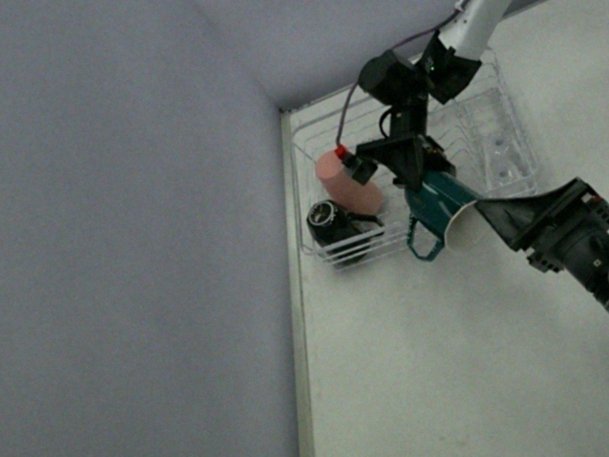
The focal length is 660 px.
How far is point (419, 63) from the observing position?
41.04 inches

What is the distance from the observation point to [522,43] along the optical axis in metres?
1.301

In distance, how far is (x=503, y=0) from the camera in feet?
3.055

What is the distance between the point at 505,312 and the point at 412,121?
0.326 meters

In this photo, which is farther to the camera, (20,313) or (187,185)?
(187,185)

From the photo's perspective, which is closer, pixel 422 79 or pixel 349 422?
pixel 422 79

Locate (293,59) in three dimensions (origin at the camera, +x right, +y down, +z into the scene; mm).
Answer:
(-24, -375, 1465)

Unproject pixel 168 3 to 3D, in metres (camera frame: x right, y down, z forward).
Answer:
(-0.252, -0.417, 1.207)

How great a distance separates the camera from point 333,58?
147.1 centimetres

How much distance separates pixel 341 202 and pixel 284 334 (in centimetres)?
25.9

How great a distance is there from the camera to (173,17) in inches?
47.44

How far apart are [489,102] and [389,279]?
15.50 inches

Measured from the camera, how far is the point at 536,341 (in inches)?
39.00

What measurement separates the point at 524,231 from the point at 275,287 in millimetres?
593

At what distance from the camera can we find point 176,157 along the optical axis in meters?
1.047

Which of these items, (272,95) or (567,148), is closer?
(567,148)

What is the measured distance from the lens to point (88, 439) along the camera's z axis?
68.4 cm
